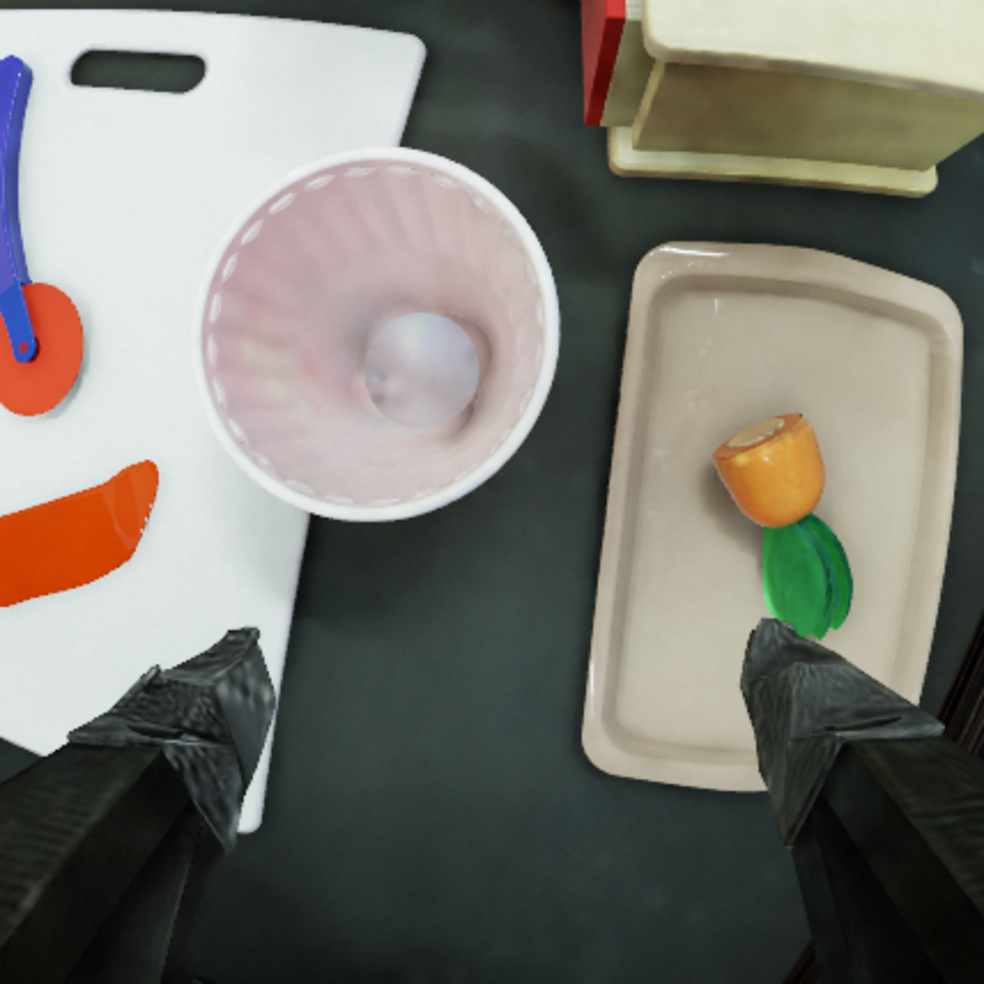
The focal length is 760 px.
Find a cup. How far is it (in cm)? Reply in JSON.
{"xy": [408, 364], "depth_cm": 30.1}
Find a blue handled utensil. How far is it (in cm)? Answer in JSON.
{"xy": [33, 325], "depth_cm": 28.8}
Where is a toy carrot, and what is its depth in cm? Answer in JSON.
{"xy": [782, 497], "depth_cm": 26.6}
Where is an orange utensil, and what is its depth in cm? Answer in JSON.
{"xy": [83, 546], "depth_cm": 29.2}
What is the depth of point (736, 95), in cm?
23.5
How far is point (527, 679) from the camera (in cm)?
30.3
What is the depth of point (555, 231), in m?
0.304
